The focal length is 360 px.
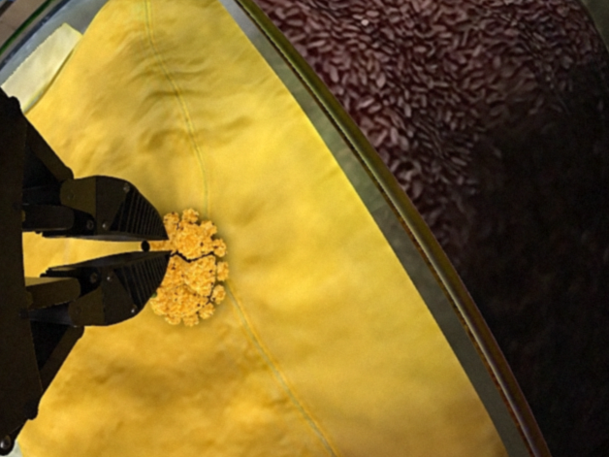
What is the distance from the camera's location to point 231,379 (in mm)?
178

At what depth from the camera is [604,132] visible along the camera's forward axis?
0.23 m

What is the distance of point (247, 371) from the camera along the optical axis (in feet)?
0.58

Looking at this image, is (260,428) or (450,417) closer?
(450,417)

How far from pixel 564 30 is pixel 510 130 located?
120 mm

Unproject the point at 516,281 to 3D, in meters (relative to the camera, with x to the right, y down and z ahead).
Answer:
(0.151, 0.037, 0.225)

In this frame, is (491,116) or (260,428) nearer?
(260,428)

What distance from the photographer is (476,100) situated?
0.26 m

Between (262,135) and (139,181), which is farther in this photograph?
(139,181)

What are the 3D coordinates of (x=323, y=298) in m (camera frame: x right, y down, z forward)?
(0.009, 0.034, 0.171)

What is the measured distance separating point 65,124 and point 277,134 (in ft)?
0.58

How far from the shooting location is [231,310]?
19.2 cm

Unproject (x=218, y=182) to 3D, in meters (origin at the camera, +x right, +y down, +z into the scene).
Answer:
(-0.045, -0.024, 0.186)

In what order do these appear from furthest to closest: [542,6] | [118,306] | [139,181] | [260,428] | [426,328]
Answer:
[542,6], [139,181], [260,428], [426,328], [118,306]

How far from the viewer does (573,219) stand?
228 mm

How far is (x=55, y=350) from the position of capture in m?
0.09

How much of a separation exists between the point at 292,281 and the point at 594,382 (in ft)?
0.88

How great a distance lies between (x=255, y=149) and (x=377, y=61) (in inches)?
5.63

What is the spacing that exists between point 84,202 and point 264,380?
0.12 m

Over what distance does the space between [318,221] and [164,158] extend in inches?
3.73

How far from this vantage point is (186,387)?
182mm

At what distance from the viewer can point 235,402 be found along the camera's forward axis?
0.17 m

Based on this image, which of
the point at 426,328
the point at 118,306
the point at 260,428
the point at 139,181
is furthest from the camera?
the point at 139,181
